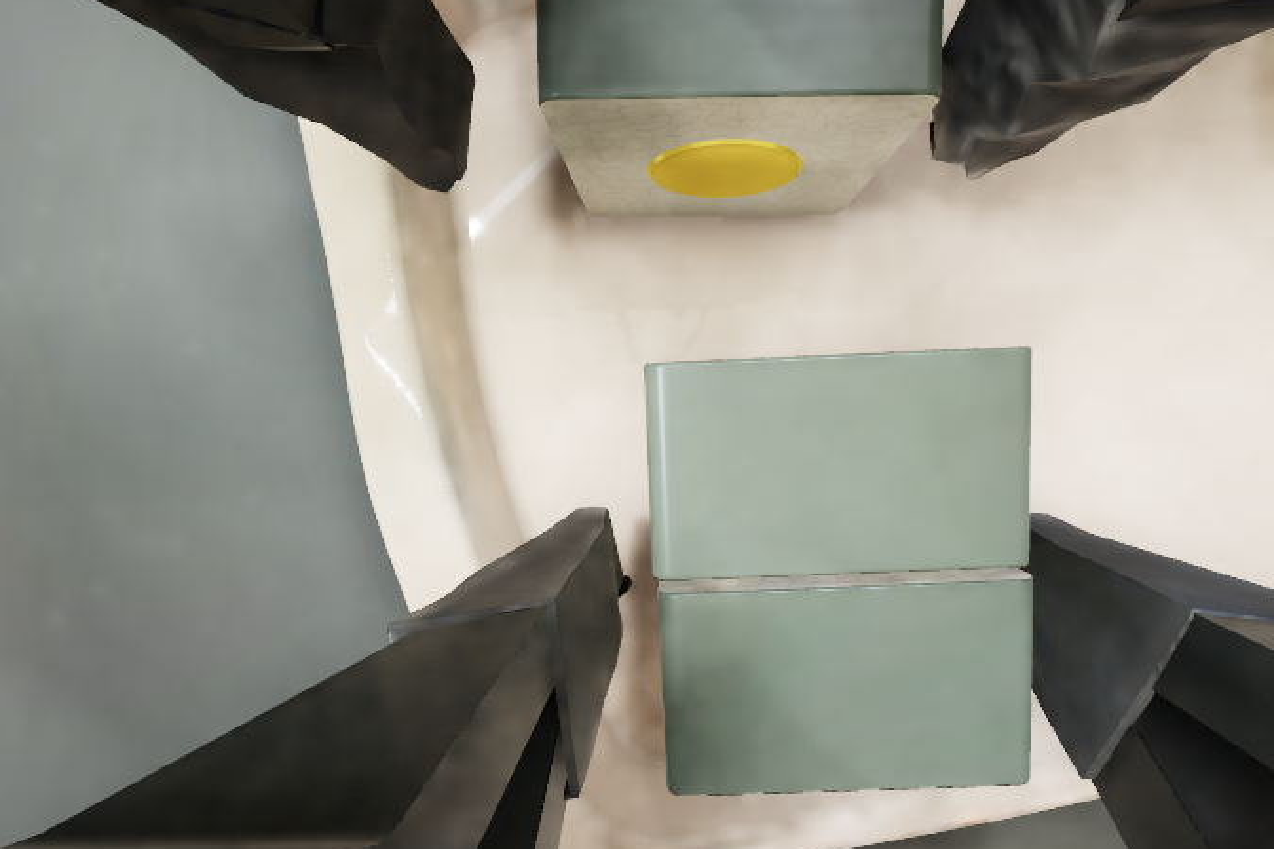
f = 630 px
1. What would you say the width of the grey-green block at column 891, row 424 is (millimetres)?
21 mm
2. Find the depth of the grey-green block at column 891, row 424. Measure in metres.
0.06 m
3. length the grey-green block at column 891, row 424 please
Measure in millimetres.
36 mm
